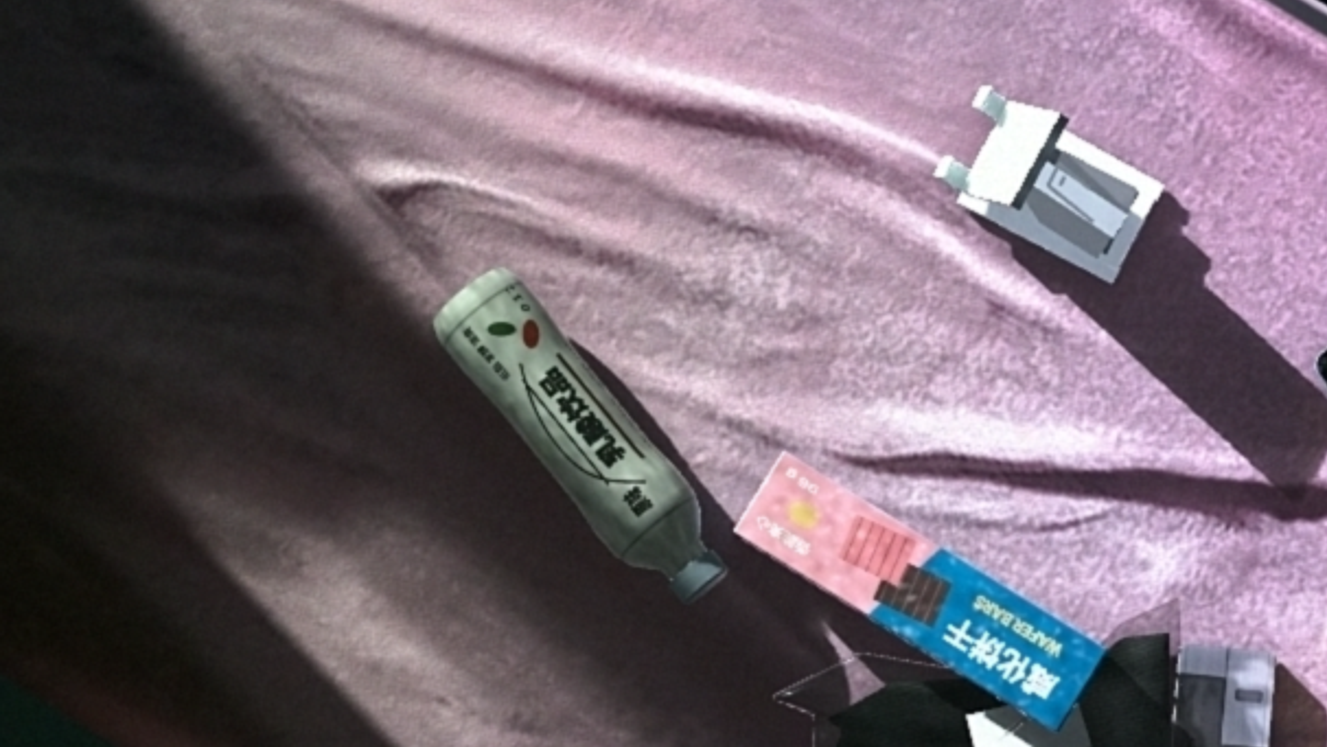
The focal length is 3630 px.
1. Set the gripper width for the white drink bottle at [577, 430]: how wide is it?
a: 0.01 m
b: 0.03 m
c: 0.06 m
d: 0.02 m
c
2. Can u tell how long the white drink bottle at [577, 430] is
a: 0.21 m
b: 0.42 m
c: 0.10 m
a
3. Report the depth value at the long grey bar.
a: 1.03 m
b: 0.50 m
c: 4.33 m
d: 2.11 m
d
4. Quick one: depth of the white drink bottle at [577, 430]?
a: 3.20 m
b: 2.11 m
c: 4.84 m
b
